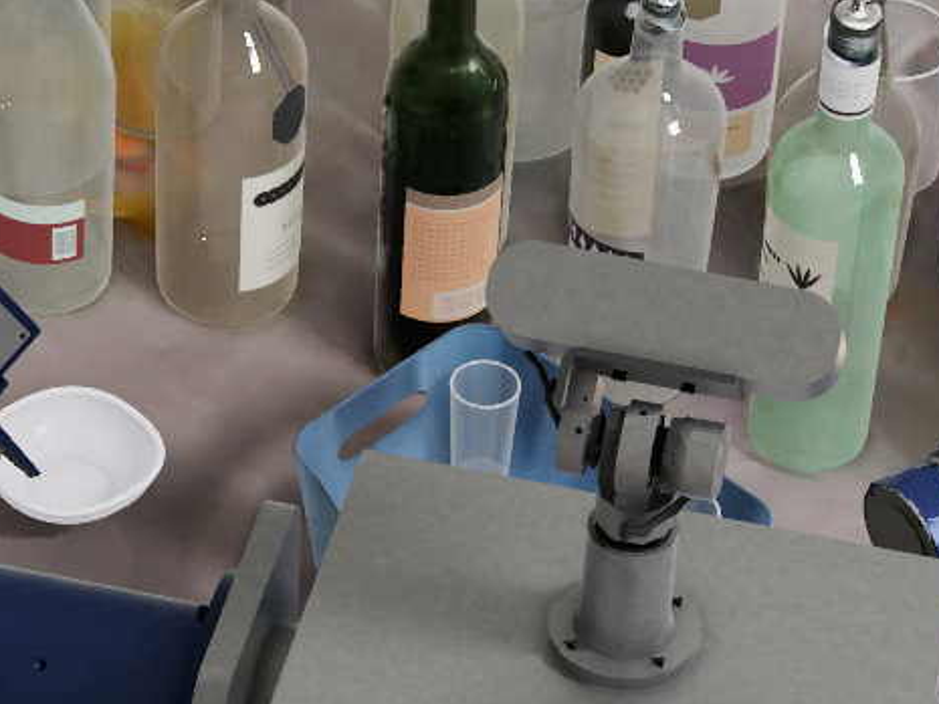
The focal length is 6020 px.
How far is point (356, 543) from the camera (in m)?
2.70
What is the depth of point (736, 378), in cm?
256.0
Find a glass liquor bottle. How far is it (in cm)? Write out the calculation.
Location: (253, 122)
Endpoints: (155, 138), (304, 138)
Size in the image = 304 - 155 = 149 px
Actual size ≈ 8.6 cm
Depth = focal length × actual size / size in the image = 6020 × 8.6 / 149 = 347.5 cm
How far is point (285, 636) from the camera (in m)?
2.73
